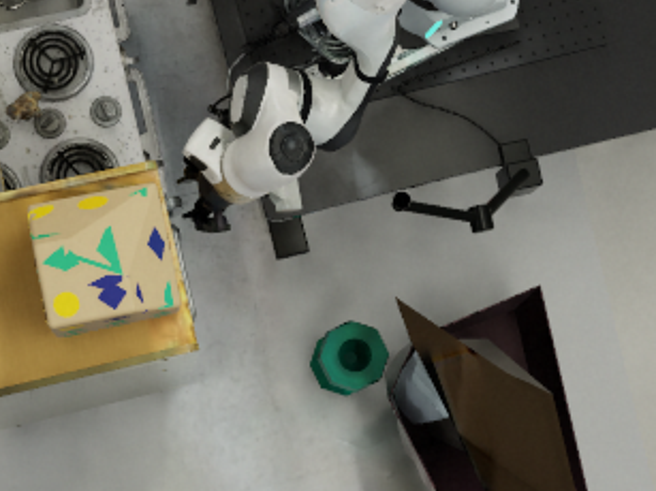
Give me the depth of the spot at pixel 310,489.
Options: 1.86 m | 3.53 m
3.53 m
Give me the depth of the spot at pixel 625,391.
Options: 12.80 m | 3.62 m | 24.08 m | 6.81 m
3.62 m
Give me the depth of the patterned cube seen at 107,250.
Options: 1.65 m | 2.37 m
2.37 m
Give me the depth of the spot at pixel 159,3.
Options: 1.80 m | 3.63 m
3.63 m
